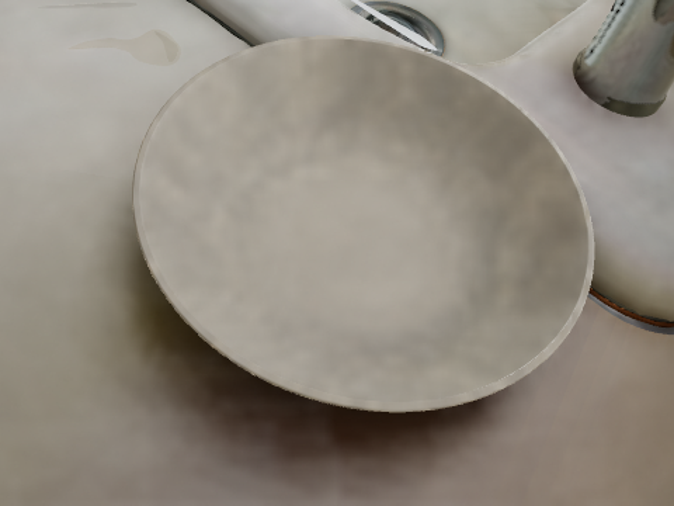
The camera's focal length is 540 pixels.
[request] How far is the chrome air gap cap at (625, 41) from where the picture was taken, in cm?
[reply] 22.3 centimeters
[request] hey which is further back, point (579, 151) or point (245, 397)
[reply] point (579, 151)
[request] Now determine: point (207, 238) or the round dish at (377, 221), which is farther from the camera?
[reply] the round dish at (377, 221)
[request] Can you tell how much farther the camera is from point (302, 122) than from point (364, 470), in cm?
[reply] 5.0 centimeters
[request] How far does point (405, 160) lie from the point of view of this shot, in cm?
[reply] 20.7 centimeters
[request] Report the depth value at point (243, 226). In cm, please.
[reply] 18.1 centimeters
